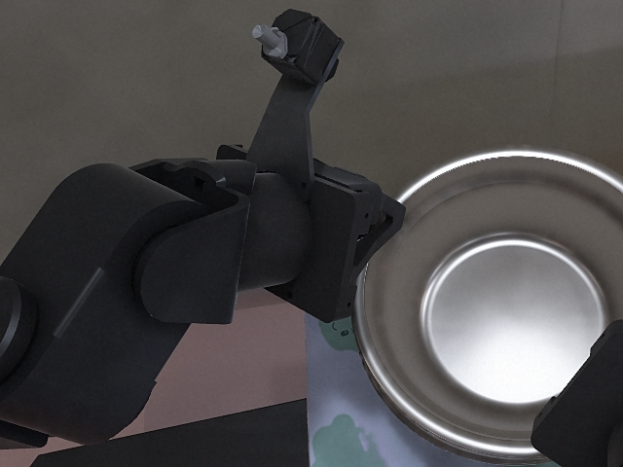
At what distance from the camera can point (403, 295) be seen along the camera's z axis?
0.453m

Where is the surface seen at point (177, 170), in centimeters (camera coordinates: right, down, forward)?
(-6.2, -2.9, 33.3)

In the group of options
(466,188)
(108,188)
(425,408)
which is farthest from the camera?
(466,188)

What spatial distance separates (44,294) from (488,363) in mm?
272

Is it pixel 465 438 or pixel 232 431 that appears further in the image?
pixel 232 431

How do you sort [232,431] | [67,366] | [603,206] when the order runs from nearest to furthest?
[67,366] < [603,206] < [232,431]

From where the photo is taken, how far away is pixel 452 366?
44.5 cm

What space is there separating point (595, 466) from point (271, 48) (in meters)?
0.227

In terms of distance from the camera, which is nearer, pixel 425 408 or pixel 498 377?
pixel 425 408

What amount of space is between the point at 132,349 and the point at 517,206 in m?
0.267

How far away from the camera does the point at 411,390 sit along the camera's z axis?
39.8 centimetres

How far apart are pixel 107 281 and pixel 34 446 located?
4.00 inches

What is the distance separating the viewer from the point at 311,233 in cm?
34.6

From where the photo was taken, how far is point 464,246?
0.473 meters

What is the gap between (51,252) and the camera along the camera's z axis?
28.7 centimetres

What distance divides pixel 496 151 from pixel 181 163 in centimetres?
19.5

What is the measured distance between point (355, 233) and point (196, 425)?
0.838m

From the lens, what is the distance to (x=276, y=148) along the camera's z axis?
0.353 meters

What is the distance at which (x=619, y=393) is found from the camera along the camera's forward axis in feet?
0.919

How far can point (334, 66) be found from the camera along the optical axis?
34.8 cm

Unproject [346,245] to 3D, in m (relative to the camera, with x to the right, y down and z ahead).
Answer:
(0.016, 0.006, 0.332)

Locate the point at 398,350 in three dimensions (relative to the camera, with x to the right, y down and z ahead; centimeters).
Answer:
(5.1, 6.9, 42.3)

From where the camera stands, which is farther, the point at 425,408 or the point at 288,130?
the point at 425,408
